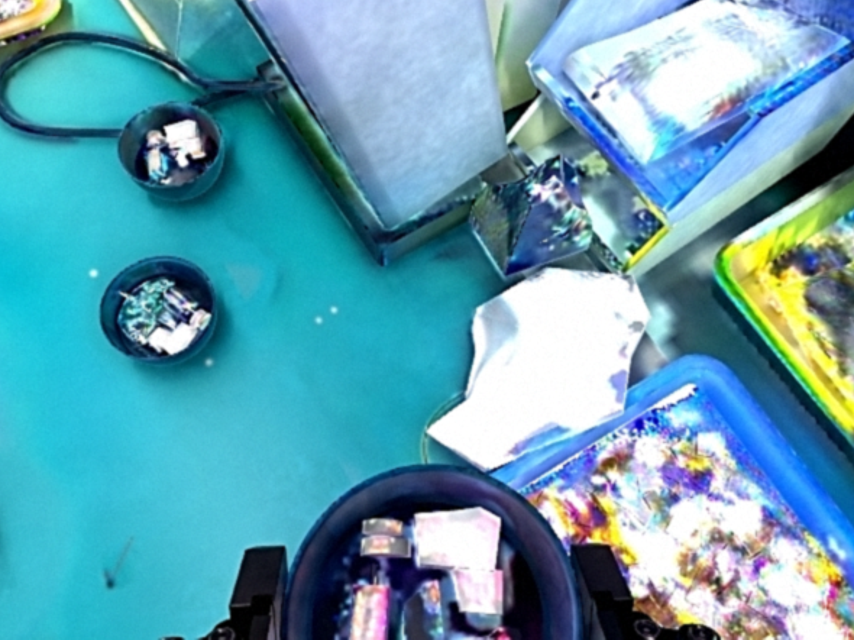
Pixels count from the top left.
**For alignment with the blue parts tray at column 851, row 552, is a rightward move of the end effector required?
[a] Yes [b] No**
[a] Yes

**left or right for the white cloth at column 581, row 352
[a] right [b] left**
[a] right

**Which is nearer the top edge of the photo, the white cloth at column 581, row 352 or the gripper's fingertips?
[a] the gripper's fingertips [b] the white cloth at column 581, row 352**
[b] the white cloth at column 581, row 352

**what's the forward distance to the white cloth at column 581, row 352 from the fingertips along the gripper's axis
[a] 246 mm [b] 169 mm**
[a] 246 mm

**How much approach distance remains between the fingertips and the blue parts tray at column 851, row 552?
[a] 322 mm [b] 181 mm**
[b] 181 mm

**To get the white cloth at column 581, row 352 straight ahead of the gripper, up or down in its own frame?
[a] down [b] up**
[a] down

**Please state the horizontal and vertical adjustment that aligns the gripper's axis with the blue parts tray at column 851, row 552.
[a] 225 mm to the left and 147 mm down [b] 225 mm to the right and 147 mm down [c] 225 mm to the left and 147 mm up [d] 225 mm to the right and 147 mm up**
[b] 225 mm to the right and 147 mm down

